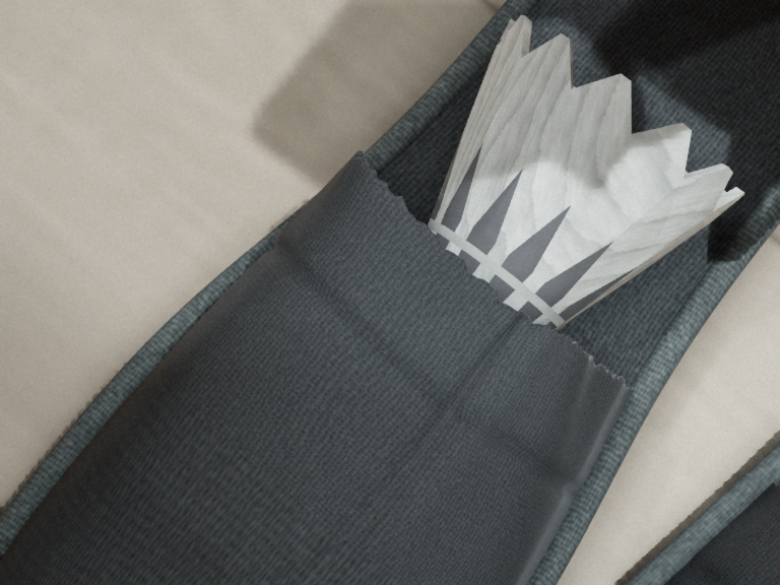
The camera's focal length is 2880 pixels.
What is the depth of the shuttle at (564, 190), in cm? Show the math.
Physical size ≈ 5.1 cm
Edges: (470, 113), (654, 263)
Size in the image = √((654 − 470)² + (263 − 113)²) = 237 px
Depth = focal length × physical size ÷ size in the image = 2880 × 5.1 ÷ 237 = 62.0 cm
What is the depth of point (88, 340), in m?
0.655
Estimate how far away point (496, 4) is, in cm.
68.5
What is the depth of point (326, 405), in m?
0.581
